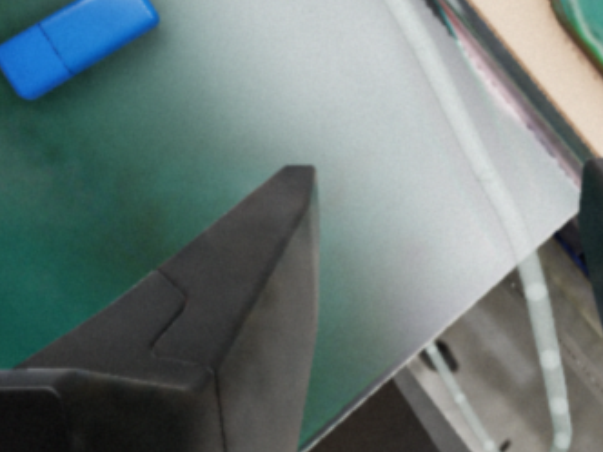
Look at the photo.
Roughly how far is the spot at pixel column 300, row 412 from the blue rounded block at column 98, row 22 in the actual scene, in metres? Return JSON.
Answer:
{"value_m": 0.256}
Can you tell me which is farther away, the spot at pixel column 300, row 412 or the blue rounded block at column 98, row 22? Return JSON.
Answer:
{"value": "blue rounded block at column 98, row 22"}
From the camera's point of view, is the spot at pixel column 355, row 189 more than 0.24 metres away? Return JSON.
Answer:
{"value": true}
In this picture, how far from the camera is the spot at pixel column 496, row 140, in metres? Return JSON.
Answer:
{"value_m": 0.348}
